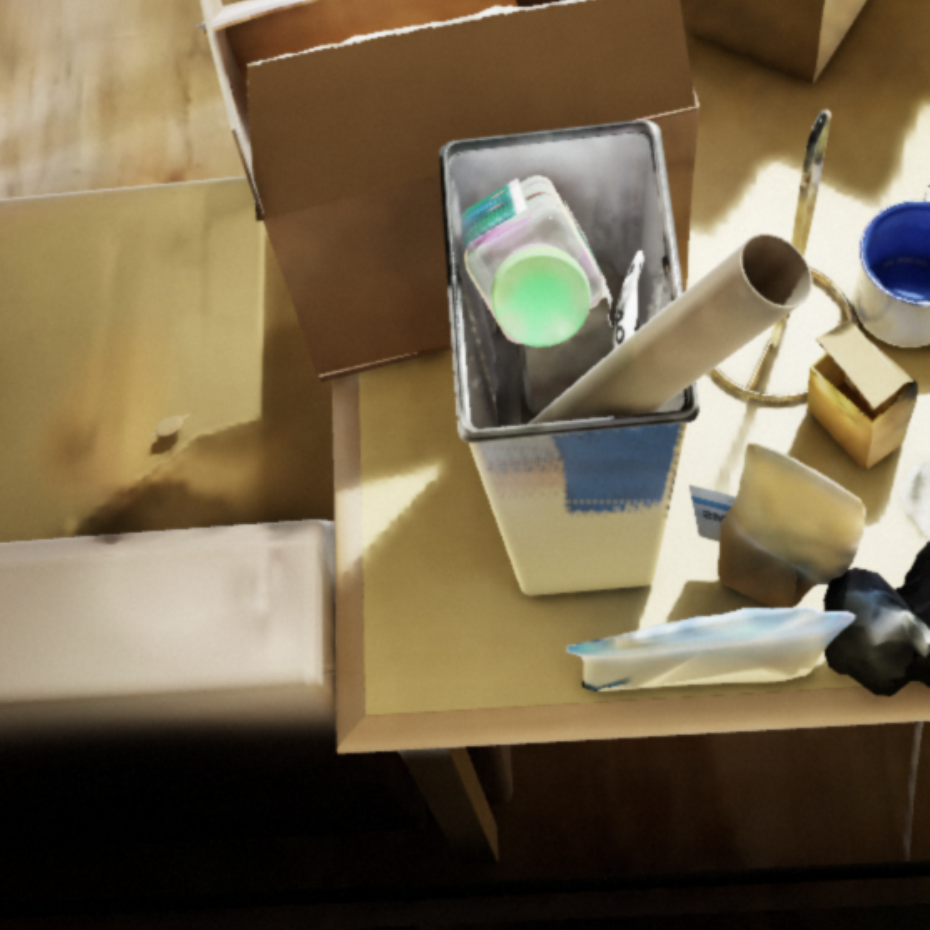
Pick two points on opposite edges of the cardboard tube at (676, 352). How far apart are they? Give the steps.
Real size ≈ 4.5 cm
Endpoints: (649, 319), (698, 378)
Size in the image = √((698 - 649)² + (378 - 319)²) = 77 px
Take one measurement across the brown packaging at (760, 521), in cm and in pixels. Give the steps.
Real size ≈ 12.4 cm
Endpoints: (689, 486), (849, 566)
Size in the image = √((849 - 689)² + (566 - 486)²) = 179 px
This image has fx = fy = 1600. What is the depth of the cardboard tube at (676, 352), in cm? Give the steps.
Depth = focal length × real size / size in the image = 1600 × 4.5 / 77 = 93.5 cm
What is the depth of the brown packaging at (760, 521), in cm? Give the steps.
Depth = focal length × real size / size in the image = 1600 × 12.4 / 179 = 110.8 cm
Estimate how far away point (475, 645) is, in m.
1.29
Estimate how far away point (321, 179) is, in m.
1.16
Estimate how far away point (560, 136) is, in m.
1.07
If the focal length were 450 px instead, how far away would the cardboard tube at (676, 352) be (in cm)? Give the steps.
Depth = focal length × real size / size in the image = 450 × 4.5 / 77 = 26.3 cm
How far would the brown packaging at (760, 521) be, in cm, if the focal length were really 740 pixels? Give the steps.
Depth = focal length × real size / size in the image = 740 × 12.4 / 179 = 51.3 cm
